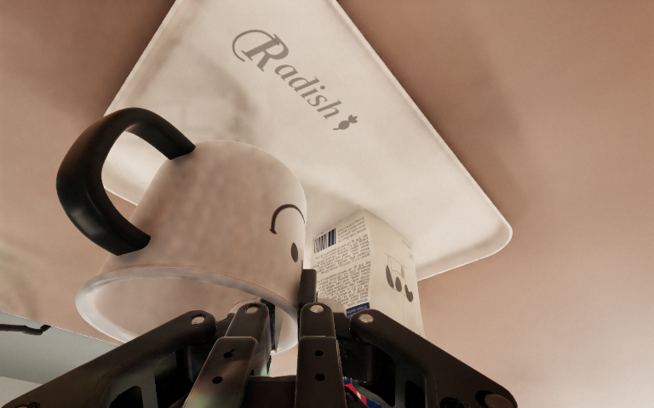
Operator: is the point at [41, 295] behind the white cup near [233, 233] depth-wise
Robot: Yes.
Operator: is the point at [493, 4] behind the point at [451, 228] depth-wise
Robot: No.
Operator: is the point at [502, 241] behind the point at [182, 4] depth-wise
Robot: Yes.
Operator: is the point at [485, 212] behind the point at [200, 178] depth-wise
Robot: Yes.
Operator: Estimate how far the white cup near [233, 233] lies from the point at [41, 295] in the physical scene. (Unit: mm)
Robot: Looks like 486 millimeters.
